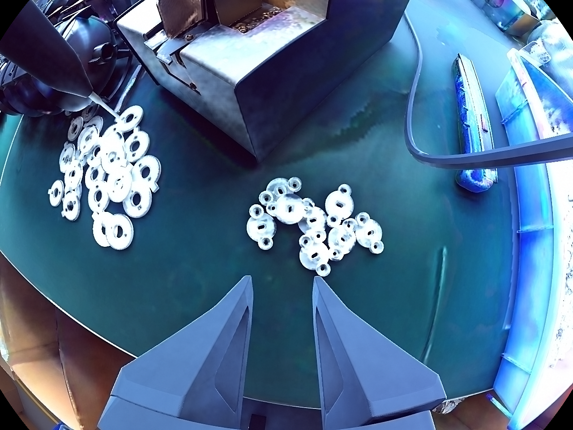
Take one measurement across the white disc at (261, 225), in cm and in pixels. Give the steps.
Physical size ≈ 1.9 cm
Edges: (250, 237), (272, 216)
Size in pixels = √((272 - 250)² + (237 - 216)²) = 30 px
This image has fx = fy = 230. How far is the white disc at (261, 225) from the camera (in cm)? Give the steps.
Depth = focal length × physical size / size in pixels = 230 × 1.9 / 30 = 14.6 cm
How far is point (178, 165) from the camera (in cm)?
15.1
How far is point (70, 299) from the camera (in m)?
0.137
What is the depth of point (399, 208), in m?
0.147
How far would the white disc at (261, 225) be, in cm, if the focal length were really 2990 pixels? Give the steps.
Depth = focal length × physical size / size in pixels = 2990 × 1.9 / 30 = 189.4 cm
